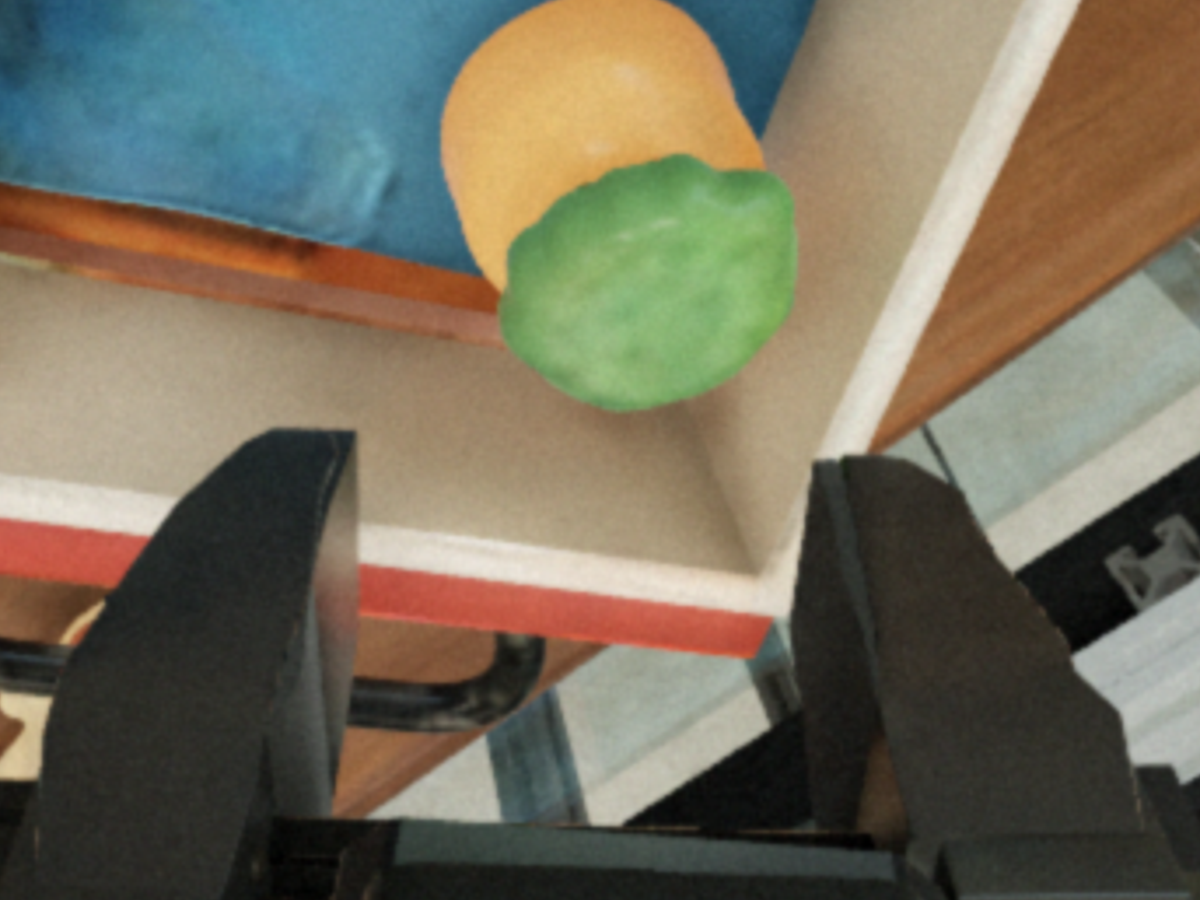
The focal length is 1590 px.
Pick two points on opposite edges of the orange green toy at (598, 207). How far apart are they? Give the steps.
Real size ~ 3.5 cm
Opposite edges: (472, 254), (758, 148)
Size in the image = sqrt((758 - 472)**2 + (254 - 148)**2) = 305 px
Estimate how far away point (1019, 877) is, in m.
0.096
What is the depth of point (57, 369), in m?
0.183
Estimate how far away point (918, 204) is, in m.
0.166
